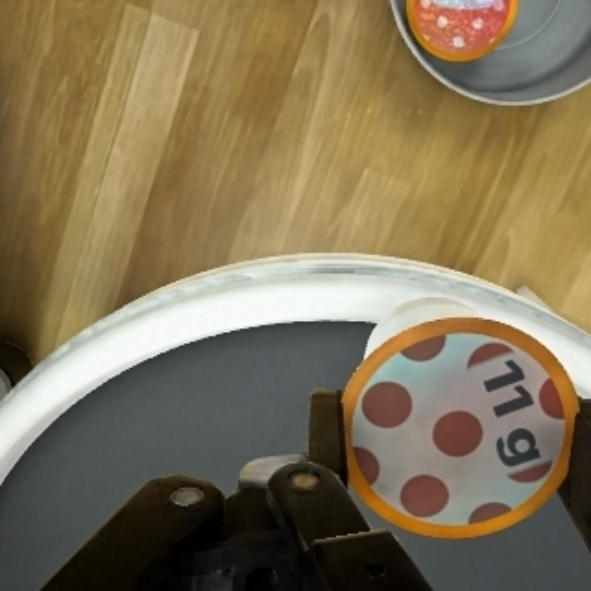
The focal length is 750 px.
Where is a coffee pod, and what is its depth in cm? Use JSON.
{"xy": [427, 457], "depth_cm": 15.8}
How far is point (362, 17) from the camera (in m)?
0.391
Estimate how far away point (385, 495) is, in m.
0.161
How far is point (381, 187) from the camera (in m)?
0.415
